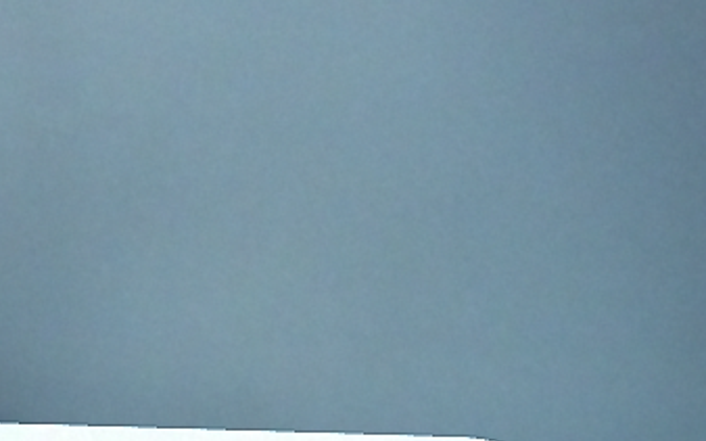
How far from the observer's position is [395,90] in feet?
12.513

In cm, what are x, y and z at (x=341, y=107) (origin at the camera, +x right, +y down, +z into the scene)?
(-1.4, -14.1, 383.2)

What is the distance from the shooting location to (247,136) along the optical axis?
3865 millimetres

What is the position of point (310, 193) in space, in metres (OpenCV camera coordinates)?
(-0.054, -0.034, 3.859)

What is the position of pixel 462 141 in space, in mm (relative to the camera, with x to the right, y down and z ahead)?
(136, -98, 3806)

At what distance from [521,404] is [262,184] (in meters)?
0.427

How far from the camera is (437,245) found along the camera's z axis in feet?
12.578

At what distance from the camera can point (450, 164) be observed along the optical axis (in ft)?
12.512

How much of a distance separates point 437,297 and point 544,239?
15.5 centimetres

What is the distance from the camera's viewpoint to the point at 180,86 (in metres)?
3.874

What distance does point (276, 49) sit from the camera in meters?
3.839

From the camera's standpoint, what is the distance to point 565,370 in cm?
382.4

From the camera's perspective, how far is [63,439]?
8.165 feet

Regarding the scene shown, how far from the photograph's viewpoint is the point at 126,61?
3.884 meters
